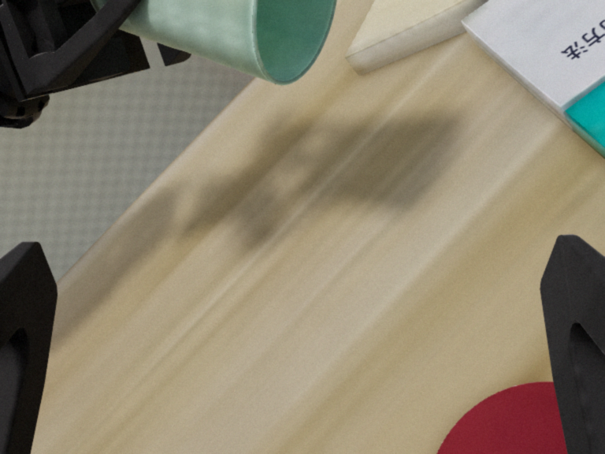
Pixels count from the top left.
Estimate the camera's range to the surface at (66, 76). Round it. Don't use digits.
Thirty-five centimetres
How far into the scene is the surface at (24, 439), counting from the camera? Round it. Don't use digits.
Eleven centimetres
Which has more distance from the camera: the surface at (521, 37) or the surface at (580, 259)?
The surface at (521, 37)
